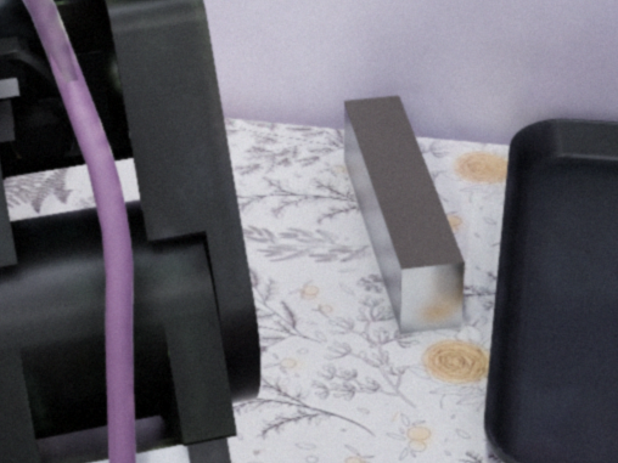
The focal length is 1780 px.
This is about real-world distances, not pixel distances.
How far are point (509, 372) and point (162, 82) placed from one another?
0.569m

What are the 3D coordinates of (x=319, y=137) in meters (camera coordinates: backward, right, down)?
(-1.223, 0.007, -0.064)

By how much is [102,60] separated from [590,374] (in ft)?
1.876

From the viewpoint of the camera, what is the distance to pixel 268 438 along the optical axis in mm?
980

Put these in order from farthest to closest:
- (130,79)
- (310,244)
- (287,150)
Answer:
(287,150), (310,244), (130,79)

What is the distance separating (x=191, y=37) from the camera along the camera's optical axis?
1.582 ft

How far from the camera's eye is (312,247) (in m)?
1.121

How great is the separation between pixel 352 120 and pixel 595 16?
17.2cm

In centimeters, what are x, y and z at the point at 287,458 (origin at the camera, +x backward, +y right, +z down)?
(-96.6, -1.2, 12.3)

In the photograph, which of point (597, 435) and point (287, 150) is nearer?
point (597, 435)

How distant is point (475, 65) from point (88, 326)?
74.8 cm

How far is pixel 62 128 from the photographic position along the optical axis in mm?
496

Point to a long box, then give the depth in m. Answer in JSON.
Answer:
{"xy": [426, 248], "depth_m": 1.038}

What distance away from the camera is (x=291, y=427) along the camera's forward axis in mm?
987

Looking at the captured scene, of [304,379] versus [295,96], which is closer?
[304,379]

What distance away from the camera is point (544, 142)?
3.908 ft

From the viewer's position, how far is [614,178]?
3.858 ft

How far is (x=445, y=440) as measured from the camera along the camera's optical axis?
0.976 m
